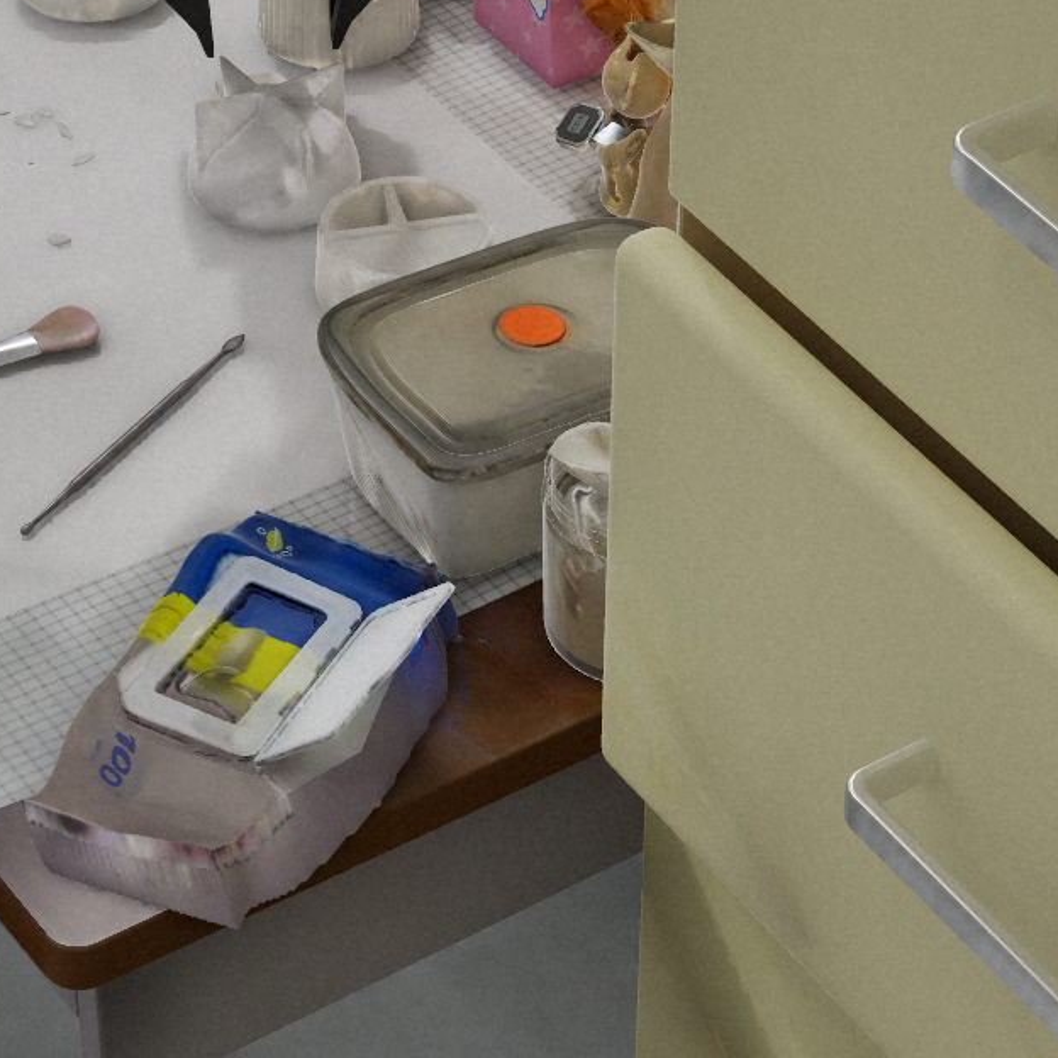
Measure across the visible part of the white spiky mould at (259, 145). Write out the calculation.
Actual size ≈ 8.0 cm
Edges: (193, 141), (357, 151)
Size in pixels = sqrt((357 - 193)^2 + (151 - 141)^2) = 164 px
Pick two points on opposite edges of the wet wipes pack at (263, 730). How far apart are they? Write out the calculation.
Actual size ≈ 12.5 cm
Edges: (130, 643), (379, 806)
Size in pixels = sqrt((379 - 130)^2 + (806 - 643)^2) = 298 px
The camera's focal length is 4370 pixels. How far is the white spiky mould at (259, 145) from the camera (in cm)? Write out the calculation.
Depth = focal length * actual size / size in pixels = 4370 * 8.0 / 164 = 213.2 cm
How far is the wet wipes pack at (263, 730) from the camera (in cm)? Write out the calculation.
Depth = focal length * actual size / size in pixels = 4370 * 12.5 / 298 = 183.3 cm
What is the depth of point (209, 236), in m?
2.093
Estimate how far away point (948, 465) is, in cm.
154.2
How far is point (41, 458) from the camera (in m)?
1.958
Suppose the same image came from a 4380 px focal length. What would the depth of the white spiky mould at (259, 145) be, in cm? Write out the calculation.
Depth = focal length * actual size / size in pixels = 4380 * 8.0 / 164 = 213.7 cm
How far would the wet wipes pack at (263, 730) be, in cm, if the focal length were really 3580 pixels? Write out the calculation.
Depth = focal length * actual size / size in pixels = 3580 * 12.5 / 298 = 150.2 cm
